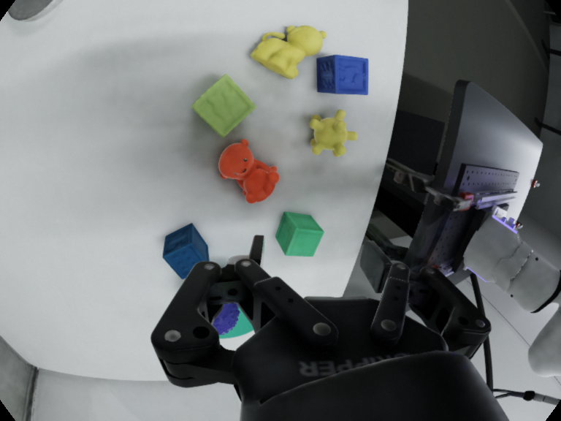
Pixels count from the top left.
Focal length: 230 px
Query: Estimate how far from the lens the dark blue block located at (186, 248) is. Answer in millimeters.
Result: Roughly 312 mm.
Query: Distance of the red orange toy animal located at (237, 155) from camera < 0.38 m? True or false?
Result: True.
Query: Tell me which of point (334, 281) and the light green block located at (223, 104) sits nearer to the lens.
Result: The light green block located at (223, 104).
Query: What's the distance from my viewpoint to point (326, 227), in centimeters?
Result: Roughly 44.8 cm.
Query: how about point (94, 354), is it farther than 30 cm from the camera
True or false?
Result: True.
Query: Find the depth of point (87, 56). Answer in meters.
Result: Roughly 0.182 m.
